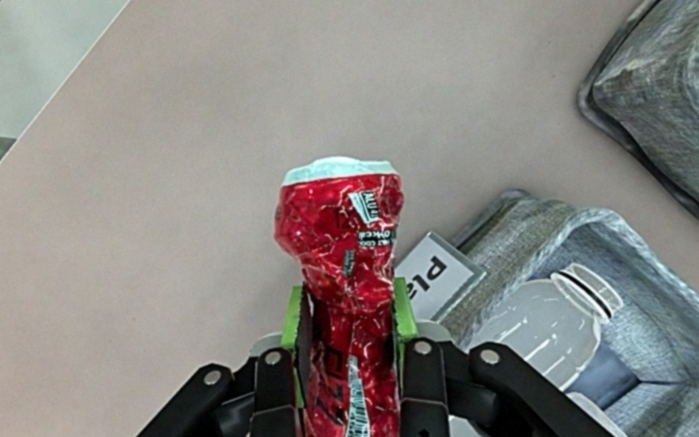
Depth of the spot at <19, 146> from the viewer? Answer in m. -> Around 0.306 m.
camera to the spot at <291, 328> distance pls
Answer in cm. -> Around 12.4 cm.
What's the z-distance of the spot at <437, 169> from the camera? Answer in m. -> Around 0.303 m.
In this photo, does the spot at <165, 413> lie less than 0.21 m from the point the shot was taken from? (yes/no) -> Yes.
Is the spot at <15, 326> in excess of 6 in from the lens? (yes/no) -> Yes.
